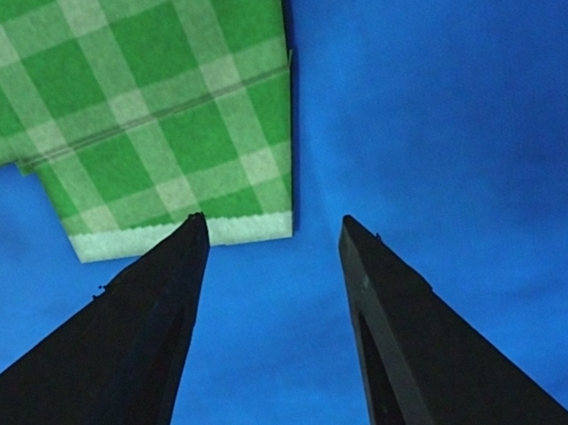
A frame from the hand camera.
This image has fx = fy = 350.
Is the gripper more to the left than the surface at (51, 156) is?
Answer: No.
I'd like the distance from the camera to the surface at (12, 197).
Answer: About 16.9 cm.
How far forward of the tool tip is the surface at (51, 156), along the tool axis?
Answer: About 5.5 cm.
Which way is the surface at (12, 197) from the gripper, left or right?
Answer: Left.
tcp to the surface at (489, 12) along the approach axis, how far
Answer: About 7.8 cm.
